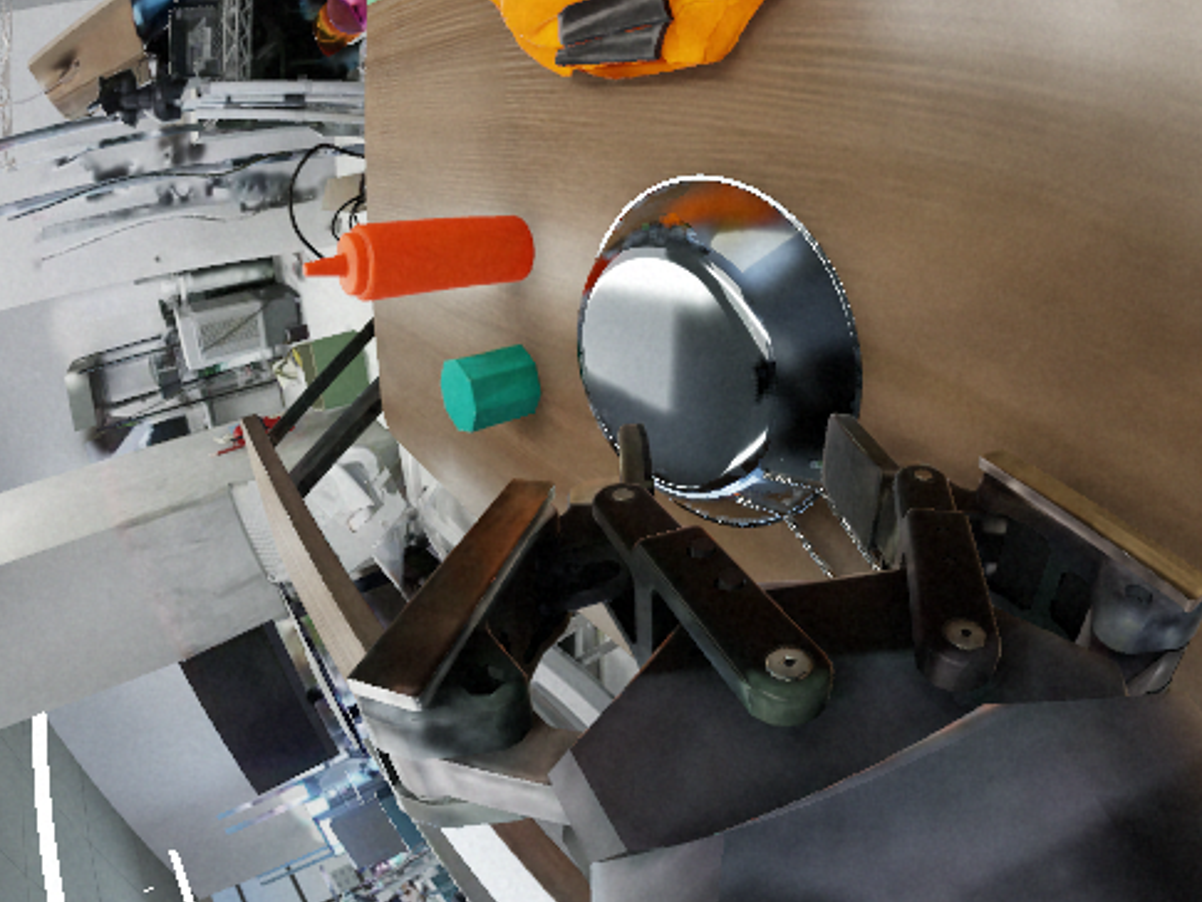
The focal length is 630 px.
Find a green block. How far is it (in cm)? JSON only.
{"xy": [467, 392], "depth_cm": 30.3}
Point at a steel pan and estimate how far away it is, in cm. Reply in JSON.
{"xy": [729, 350], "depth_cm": 19.2}
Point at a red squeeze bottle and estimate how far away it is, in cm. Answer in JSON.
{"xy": [420, 268], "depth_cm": 25.7}
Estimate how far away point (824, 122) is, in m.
0.170
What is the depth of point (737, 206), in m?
0.196
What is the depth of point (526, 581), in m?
0.111
